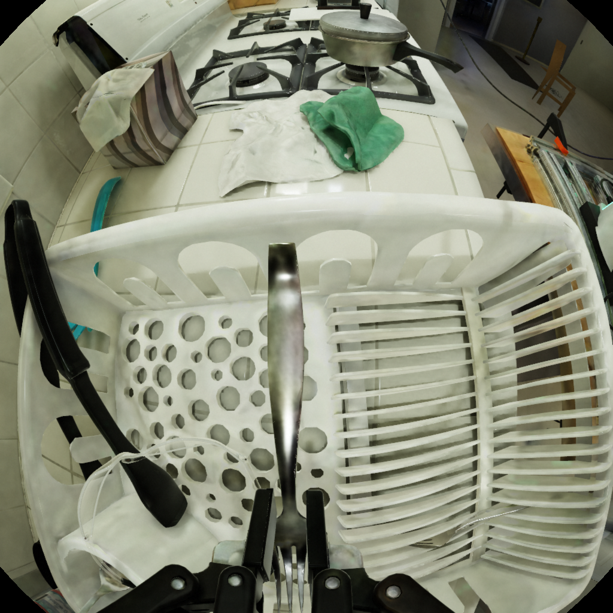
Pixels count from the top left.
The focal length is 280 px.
How far to the side of the end effector does the black handled utensil at (26,254) lie? Give it in inches.
Looks like 7.8 in left.
Which one is the hand closer to, the teal plastic salad fork at (101,203) or the white dish rack at (500,274)?
The nearer one: the white dish rack.
How far ahead of your fingertips is the green cloth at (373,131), counting only the way the gripper faces? Give it in inches.
11.3 in ahead.
What left/right and up/down correction puts the green cloth dead ahead of the jaws? Give it in inches.
You'd go 3.8 in right and 9.7 in up.
What's the depth of the black handled utensil at (26,254) in this frame? Give it in inches.
Around 4.9 in.
